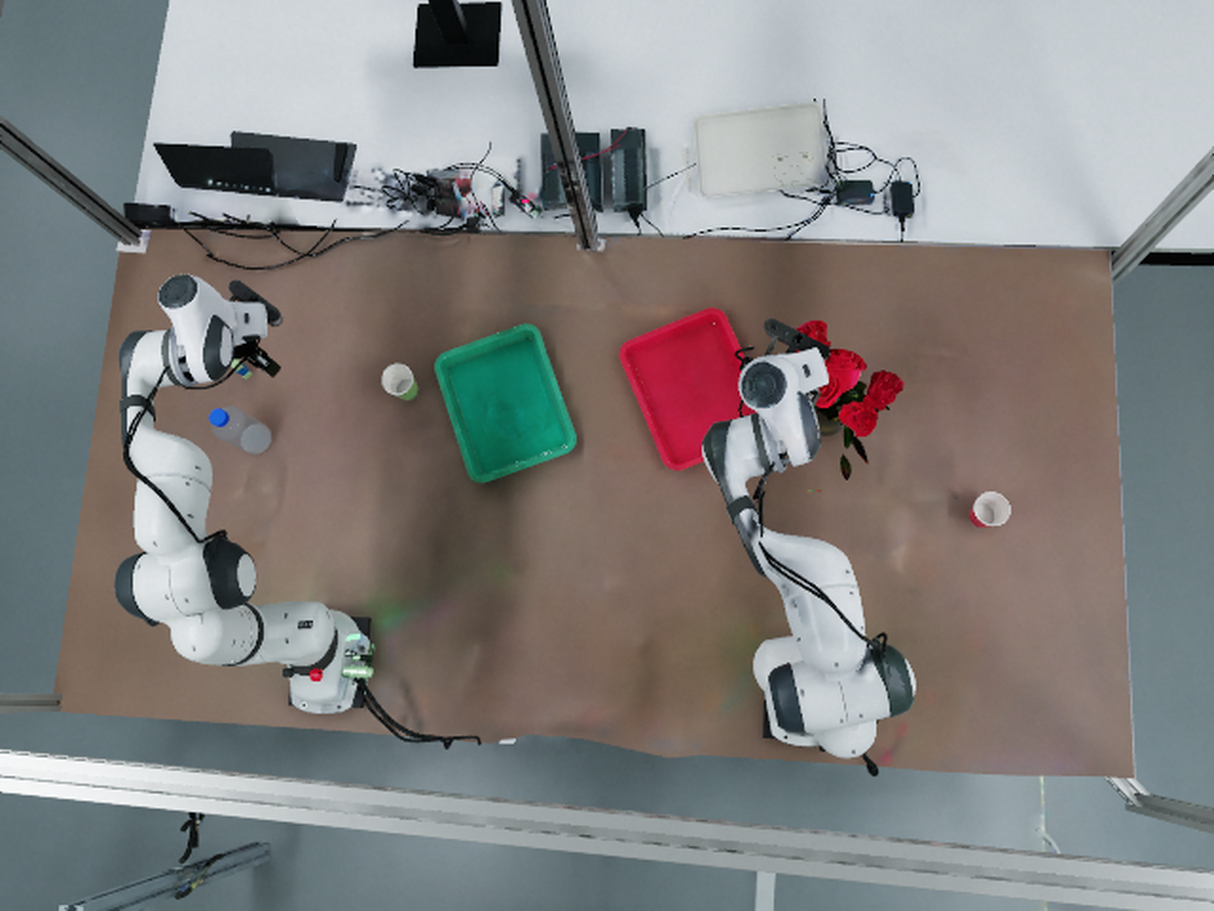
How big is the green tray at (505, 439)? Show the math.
Actual span ≈ 33.0 cm
Edges: (481, 339), (526, 468)
Span in the image = √((526 − 481)² + (468 − 339)²) = 137 px
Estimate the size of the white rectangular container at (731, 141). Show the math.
Actual span ≈ 30.9 cm
Edges: (696, 157), (824, 142)
Span in the image = √((824 − 696)² + (157 − 142)²) = 129 px
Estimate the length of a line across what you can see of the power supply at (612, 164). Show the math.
Actual span ≈ 18.4 cm
Edges: (610, 138), (616, 212)
Span in the image = √((616 − 610)² + (212 − 138)²) = 74 px
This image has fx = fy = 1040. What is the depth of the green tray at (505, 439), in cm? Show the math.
Distance from the camera = focal length × actual span ÷ span in the image = 1040 × 33.0 ÷ 137 = 250.5 cm
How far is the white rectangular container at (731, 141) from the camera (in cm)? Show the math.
Distance from the camera = focal length × actual span ÷ span in the image = 1040 × 30.9 ÷ 129 = 249.1 cm
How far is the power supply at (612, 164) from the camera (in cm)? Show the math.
Distance from the camera = focal length × actual span ÷ span in the image = 1040 × 18.4 ÷ 74 = 258.6 cm
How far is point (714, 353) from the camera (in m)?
2.402
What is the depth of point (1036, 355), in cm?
233.6
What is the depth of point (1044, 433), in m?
2.296
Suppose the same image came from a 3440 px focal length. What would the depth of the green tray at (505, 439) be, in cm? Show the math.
Distance from the camera = focal length × actual span ÷ span in the image = 3440 × 33.0 ÷ 137 = 828.6 cm
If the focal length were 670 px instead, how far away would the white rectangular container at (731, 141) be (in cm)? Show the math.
Distance from the camera = focal length × actual span ÷ span in the image = 670 × 30.9 ÷ 129 = 160.5 cm
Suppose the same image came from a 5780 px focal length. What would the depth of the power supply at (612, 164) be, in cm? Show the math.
Distance from the camera = focal length × actual span ÷ span in the image = 5780 × 18.4 ÷ 74 = 1437.2 cm
